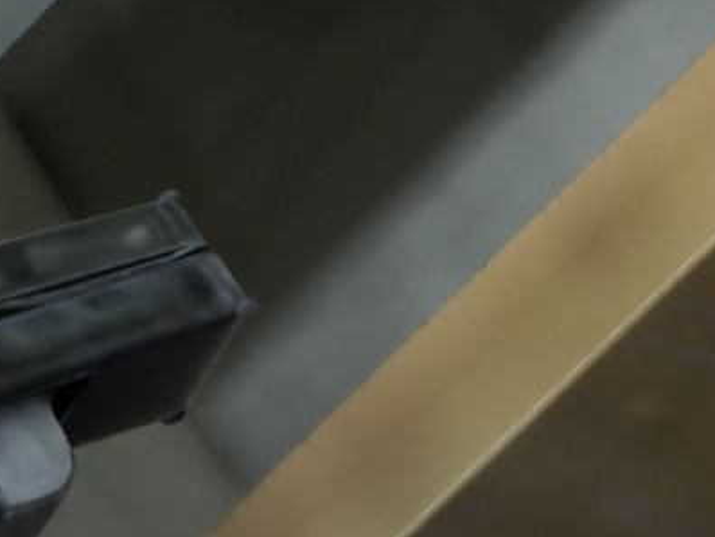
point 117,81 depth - 28.8 inches
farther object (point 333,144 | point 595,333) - point 333,144
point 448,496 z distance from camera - 20.9 inches
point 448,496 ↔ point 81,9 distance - 8.8 inches
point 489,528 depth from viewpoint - 21.3 inches
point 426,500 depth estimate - 21.0 inches
